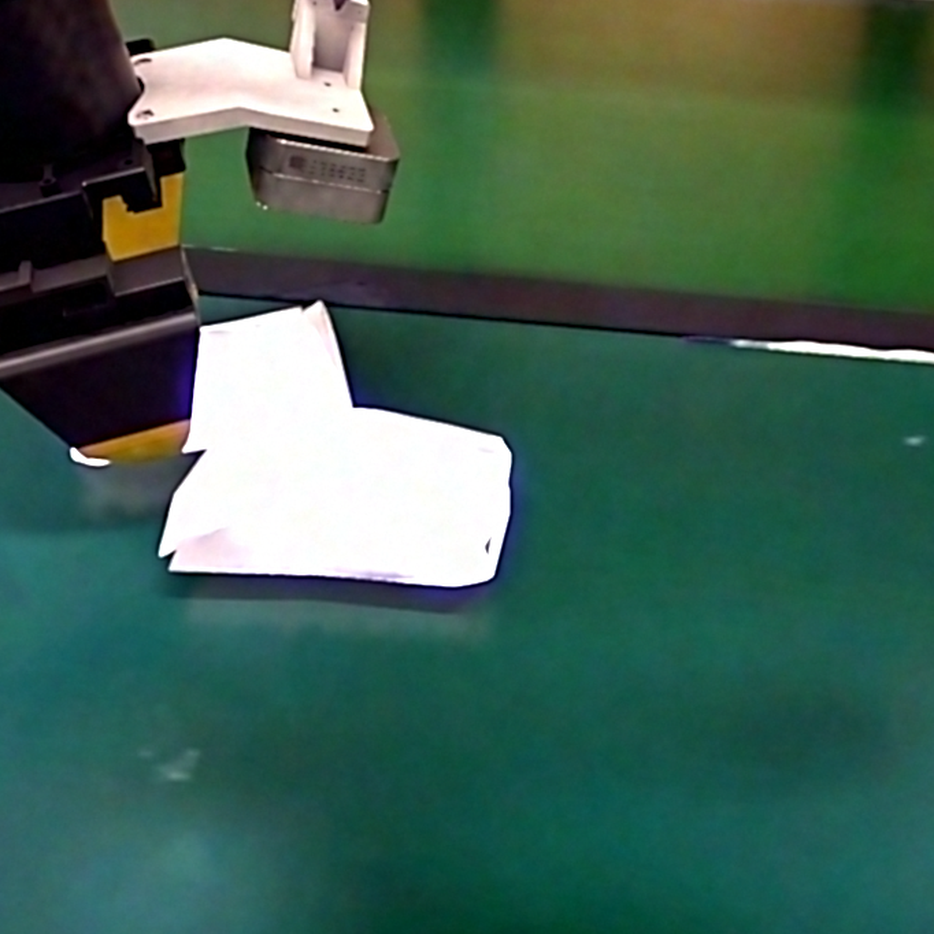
With the gripper opened to 2 in, will the white packet at <388, 522> fit between the fingers?
(A) No (B) Yes
(A) No

What's the camera's distance to the white packet at <388, 522>?
(A) 2.3 in (B) 8.3 in (C) 15.7 in (D) 4.4 in
(C) 15.7 in

